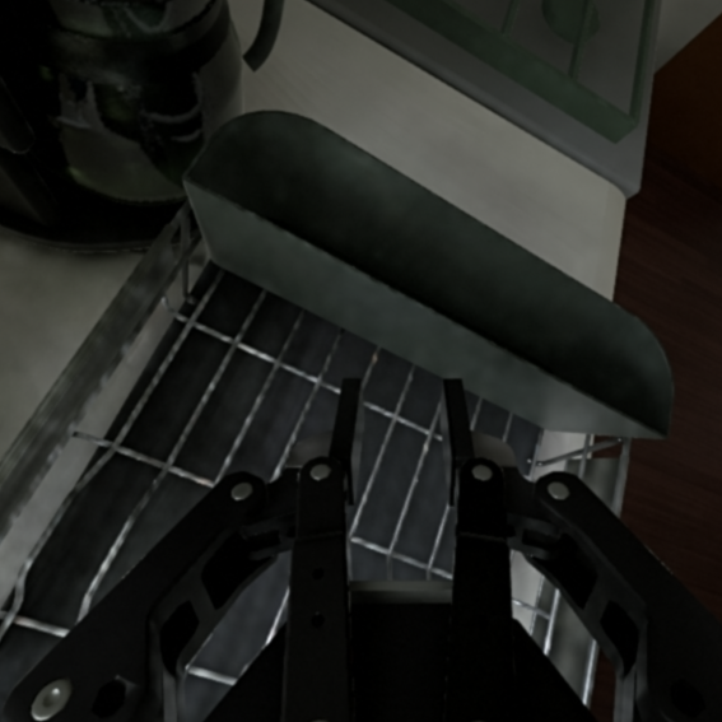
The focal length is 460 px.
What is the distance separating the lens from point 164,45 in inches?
8.44

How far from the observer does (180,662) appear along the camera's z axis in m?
0.11

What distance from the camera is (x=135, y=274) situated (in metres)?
0.23

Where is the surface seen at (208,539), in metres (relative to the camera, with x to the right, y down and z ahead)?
(-0.034, 0.040, 0.110)

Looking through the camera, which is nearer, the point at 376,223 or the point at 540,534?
the point at 540,534

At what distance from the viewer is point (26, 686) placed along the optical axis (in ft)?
0.29

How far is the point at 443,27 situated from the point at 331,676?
1.884ft

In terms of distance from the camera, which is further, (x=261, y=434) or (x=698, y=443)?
(x=698, y=443)

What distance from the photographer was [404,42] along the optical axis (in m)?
0.46

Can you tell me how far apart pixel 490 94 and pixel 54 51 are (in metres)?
0.42

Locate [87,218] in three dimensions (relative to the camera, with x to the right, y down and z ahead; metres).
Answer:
(-0.184, -0.099, 0.326)

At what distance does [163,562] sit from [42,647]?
24.3cm

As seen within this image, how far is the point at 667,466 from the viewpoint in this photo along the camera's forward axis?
1.58 m

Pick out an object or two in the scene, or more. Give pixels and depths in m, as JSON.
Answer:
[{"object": "cutlery caddy", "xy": [494, 329], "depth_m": 0.353}, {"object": "dish rack", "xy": [23, 462], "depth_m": 0.234}]

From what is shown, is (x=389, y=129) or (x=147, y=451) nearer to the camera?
(x=147, y=451)

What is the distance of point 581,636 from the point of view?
0.28 m

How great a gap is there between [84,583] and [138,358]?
140 millimetres

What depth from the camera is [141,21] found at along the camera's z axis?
0.20 meters
